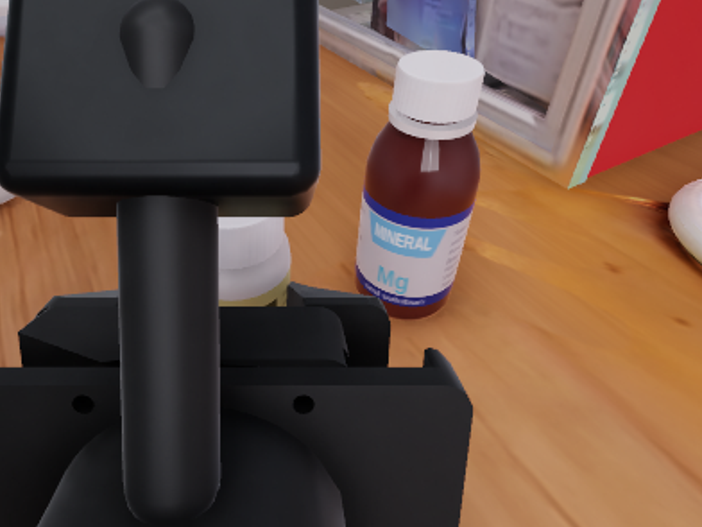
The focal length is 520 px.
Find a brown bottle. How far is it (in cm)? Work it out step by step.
Location: (437, 124)
Endpoints: (365, 173), (476, 196)
Apparent size = sqrt((476 - 365)^2 + (196 - 173)^2) = 113 px
Real size ≈ 4.2 cm
Distance from the camera = focal length * real size / apparent size = 520 * 4.2 / 113 = 19.3 cm
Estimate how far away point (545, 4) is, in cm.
32.1
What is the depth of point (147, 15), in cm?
6.5
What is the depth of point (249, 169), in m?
0.063
